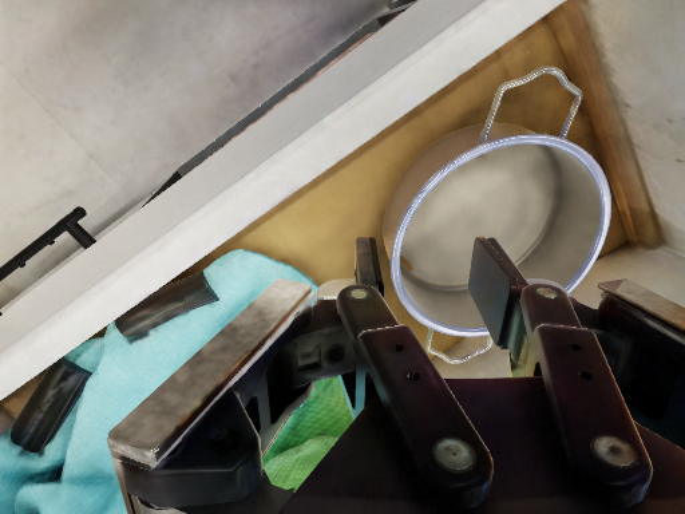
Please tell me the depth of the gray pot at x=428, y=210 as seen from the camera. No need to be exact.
23 cm.

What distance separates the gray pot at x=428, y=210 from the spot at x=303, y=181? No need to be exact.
10 cm.

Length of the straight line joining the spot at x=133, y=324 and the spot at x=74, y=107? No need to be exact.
55 cm.

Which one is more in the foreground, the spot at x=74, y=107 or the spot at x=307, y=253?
The spot at x=307, y=253.

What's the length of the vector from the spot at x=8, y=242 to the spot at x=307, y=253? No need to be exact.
68 cm.

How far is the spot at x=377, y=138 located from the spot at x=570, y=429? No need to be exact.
15 cm.

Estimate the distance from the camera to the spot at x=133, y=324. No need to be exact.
22 cm.

